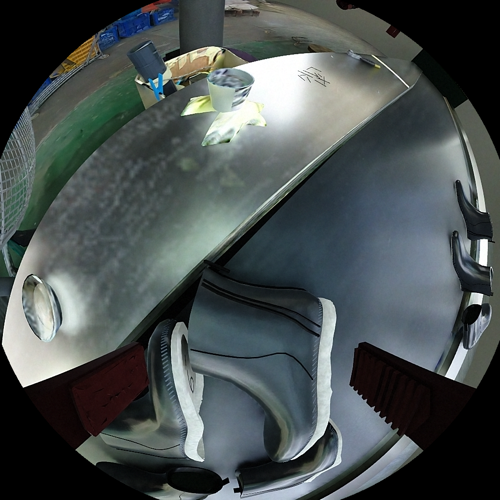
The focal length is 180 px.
fingers to the surface at (217,434) how far
Answer:
About 25.9 cm.
Let me know the depth of the dark grey boot at (239,330).
Answer:
It's roughly 14.1 cm from the lens.
What's the distance from the claw tips to the small shallow container at (54,320)?
Answer:
22.6 cm, roughly.
After a 6 cm push forward along its pointing axis, is the end effector still shy of the surface at (261,342)? (yes/no)
Answer:
yes
To center the surface at (240,139) on the gripper's axis, what sideways and vertical motion is required?
Answer:
Move 1.1 cm left and 19.6 cm up to align with the surface at (240,139).
